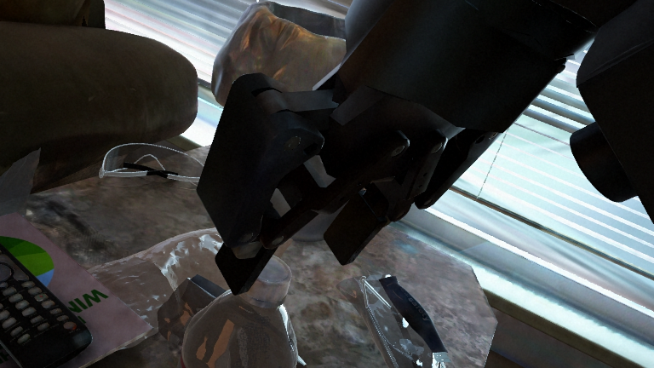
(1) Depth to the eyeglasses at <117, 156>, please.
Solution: 0.714 meters
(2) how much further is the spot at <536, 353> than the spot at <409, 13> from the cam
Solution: 0.735 meters
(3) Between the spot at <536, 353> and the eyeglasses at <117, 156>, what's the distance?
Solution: 0.735 meters
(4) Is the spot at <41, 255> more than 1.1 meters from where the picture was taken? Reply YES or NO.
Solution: NO
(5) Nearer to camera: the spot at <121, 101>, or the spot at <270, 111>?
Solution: the spot at <270, 111>
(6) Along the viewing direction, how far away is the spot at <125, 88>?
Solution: 0.718 meters
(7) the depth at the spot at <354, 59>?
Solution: 0.171 meters
